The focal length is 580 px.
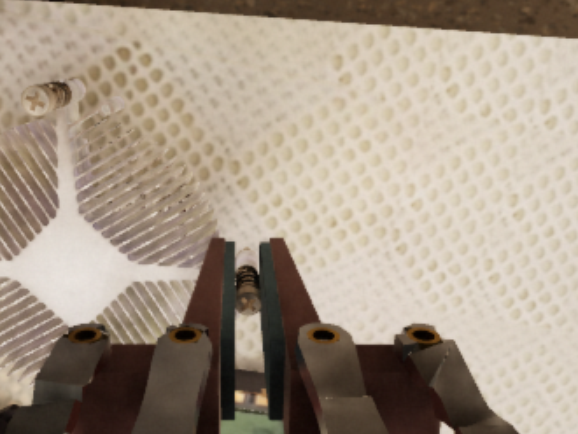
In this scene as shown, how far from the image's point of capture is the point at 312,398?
0.093 metres

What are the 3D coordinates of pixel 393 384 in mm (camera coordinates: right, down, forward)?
(18, 30, 106)

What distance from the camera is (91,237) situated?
0.169 m

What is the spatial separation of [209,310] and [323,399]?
4.4cm

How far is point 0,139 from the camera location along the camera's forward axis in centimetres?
16.2

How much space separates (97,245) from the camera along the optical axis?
17.0cm

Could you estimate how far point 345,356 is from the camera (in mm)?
101

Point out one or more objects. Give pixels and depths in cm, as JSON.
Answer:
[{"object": "silver cpu heatsink", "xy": [46, 251], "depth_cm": 17.0}]

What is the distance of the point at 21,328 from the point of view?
18.4 centimetres

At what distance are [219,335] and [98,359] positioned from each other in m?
0.027

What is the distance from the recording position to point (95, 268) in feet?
0.566

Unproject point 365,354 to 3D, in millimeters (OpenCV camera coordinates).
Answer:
(14, 26, 111)

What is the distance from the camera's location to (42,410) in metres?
0.083
